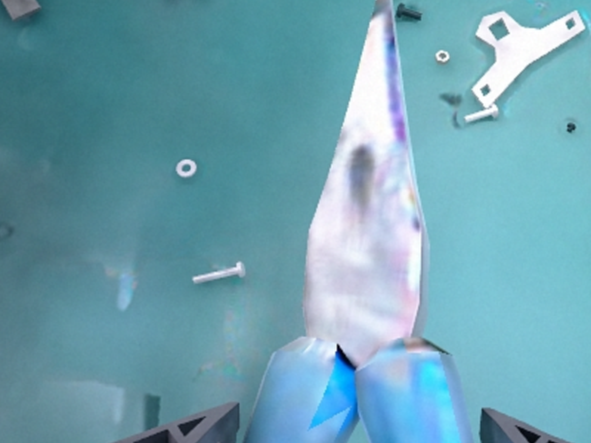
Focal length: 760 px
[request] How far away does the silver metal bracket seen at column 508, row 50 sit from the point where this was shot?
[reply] 29.4 centimetres
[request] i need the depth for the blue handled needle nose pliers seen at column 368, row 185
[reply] 12.0 centimetres
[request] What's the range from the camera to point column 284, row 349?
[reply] 11.1 centimetres
